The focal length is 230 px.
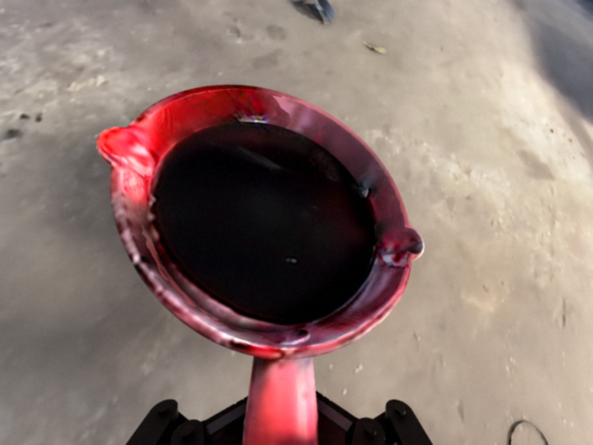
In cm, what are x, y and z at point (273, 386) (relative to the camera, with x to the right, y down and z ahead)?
(-1.0, 7.0, 9.5)

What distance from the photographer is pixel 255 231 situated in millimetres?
145

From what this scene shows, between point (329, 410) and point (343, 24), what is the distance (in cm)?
52.0

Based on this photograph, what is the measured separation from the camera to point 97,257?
192 millimetres

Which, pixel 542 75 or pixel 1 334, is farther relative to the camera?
pixel 542 75

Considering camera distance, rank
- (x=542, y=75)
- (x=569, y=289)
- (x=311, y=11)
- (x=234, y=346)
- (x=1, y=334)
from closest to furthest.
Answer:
1. (x=234, y=346)
2. (x=1, y=334)
3. (x=569, y=289)
4. (x=311, y=11)
5. (x=542, y=75)

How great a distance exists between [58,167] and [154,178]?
14.9 centimetres

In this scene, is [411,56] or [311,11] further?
[411,56]

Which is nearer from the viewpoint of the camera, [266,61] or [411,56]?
[266,61]

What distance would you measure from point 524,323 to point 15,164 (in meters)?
0.561

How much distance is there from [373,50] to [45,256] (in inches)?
19.92

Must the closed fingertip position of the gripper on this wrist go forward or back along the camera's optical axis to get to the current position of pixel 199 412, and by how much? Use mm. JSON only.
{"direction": "forward", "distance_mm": 37}

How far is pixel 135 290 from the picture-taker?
19.1cm

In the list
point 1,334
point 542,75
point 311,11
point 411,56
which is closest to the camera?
point 1,334

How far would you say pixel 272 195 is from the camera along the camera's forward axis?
0.160m

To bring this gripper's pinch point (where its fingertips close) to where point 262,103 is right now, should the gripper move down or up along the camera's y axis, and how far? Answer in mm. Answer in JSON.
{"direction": "up", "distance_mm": 188}

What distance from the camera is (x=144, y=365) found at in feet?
0.578

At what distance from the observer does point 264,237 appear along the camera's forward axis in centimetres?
14.5

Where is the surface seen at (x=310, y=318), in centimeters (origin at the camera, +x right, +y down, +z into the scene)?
(0.8, 5.6, 13.2)

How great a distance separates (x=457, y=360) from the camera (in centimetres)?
23.9

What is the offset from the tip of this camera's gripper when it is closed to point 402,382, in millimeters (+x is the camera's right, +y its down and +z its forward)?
(109, 59, 80)

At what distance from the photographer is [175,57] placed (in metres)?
0.281

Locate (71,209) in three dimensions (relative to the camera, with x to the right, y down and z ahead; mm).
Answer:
(-199, -11, 199)

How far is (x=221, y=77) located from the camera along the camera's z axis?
288 mm

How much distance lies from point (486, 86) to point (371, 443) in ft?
1.950

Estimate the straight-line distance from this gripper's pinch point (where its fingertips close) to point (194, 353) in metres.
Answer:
0.093

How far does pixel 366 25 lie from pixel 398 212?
43.0 centimetres
